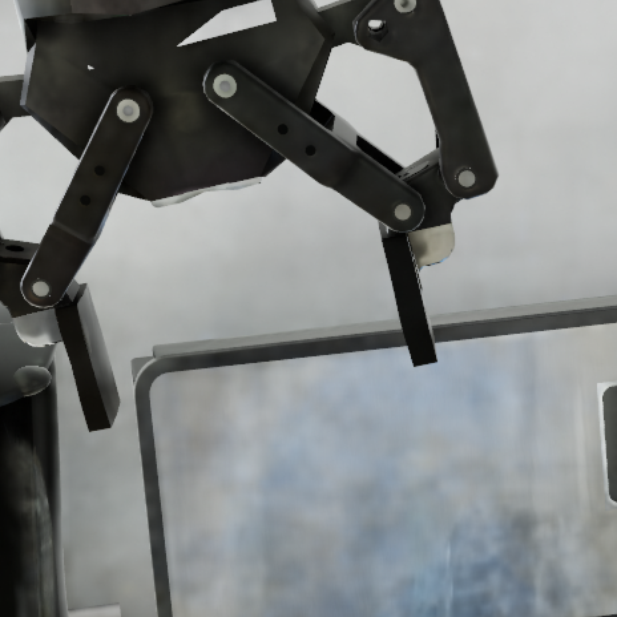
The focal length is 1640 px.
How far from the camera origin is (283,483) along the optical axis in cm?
86.0

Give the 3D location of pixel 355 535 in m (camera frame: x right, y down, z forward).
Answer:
(0.025, 0.120, 0.868)

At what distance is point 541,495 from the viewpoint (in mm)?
880

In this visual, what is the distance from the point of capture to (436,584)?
87.7 centimetres

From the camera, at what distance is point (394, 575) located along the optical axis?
2.864 ft

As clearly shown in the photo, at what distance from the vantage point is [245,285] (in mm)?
983

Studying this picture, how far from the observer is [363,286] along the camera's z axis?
995mm

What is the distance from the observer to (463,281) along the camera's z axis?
1004 millimetres

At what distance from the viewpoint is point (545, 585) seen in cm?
88.6

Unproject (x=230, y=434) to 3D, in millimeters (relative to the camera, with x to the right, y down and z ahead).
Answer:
(-40, 66, 853)

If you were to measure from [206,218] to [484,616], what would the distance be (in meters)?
0.282

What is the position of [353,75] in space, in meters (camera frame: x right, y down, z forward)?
(0.026, -0.136, 0.959)

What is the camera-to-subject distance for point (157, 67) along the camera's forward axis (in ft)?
1.394
